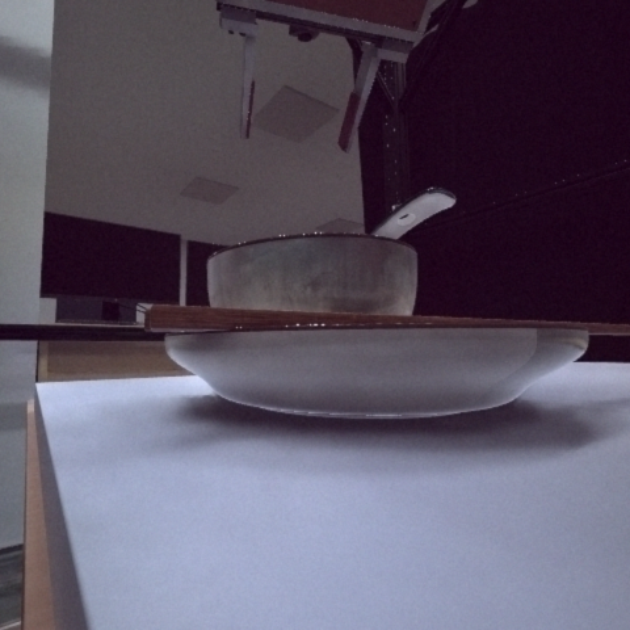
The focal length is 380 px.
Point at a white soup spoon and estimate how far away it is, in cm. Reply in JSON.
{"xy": [421, 210], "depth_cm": 15.9}
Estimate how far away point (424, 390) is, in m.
0.114
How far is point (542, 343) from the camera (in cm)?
10.7
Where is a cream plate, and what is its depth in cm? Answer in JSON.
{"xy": [402, 358], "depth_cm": 10.1}
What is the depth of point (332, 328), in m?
0.103
